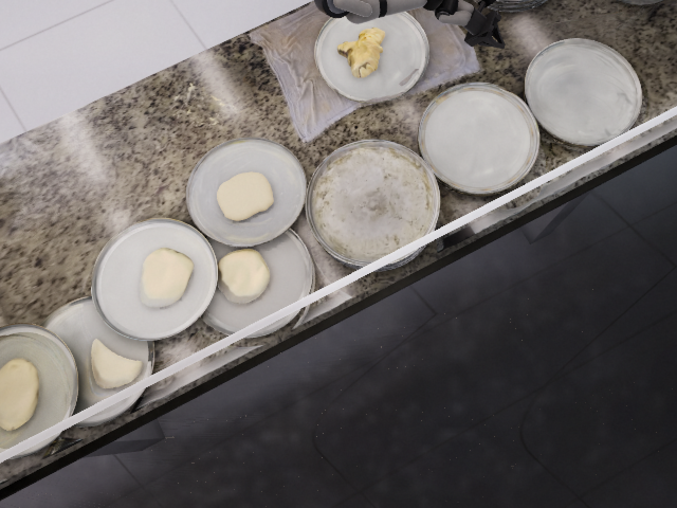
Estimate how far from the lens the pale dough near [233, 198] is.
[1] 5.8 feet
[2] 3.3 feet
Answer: 1
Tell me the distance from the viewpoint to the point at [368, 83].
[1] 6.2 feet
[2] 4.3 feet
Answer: 1
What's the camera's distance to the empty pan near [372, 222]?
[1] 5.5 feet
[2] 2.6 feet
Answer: 1
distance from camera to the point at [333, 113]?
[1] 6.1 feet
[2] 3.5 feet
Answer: 1
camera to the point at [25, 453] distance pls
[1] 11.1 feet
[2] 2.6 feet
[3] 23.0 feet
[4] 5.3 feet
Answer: 4
